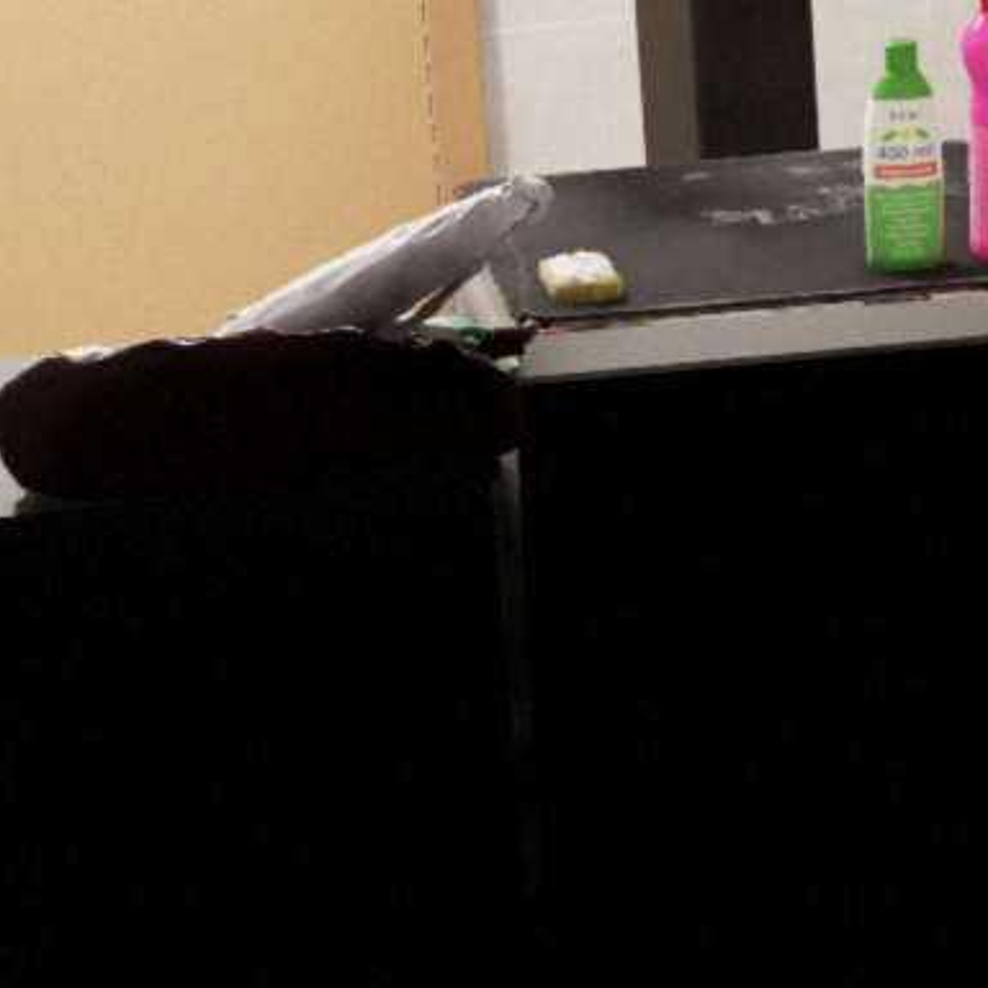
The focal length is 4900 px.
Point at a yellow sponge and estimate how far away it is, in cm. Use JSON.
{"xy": [595, 281], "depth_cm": 451.9}
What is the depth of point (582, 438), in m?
4.57
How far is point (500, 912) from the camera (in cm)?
459.8
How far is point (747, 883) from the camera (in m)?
4.73
